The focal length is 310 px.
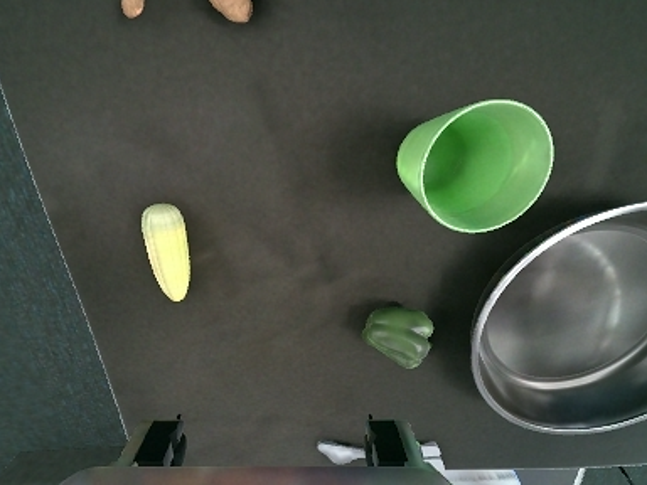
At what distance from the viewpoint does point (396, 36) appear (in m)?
0.232

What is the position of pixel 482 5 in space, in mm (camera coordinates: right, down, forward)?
(111, -168, 231)

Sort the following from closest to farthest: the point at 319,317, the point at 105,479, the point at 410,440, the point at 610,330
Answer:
the point at 105,479, the point at 410,440, the point at 319,317, the point at 610,330

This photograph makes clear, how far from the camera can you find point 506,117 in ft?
0.642

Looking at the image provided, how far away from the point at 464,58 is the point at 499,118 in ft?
0.241

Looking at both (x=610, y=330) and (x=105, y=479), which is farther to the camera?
(x=610, y=330)

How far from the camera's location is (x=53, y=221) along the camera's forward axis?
0.255m

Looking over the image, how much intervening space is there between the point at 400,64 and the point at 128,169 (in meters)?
0.233

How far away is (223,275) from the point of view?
287 millimetres

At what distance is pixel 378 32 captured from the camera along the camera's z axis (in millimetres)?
230

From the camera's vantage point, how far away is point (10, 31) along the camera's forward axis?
20.5 centimetres

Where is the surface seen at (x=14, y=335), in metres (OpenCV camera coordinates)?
(-1.004, 0.302, 0.905)

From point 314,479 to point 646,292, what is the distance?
0.405 meters

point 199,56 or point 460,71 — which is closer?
point 199,56

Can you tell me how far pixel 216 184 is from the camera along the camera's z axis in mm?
257

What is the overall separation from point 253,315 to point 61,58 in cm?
26.3

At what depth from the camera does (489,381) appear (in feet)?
1.083
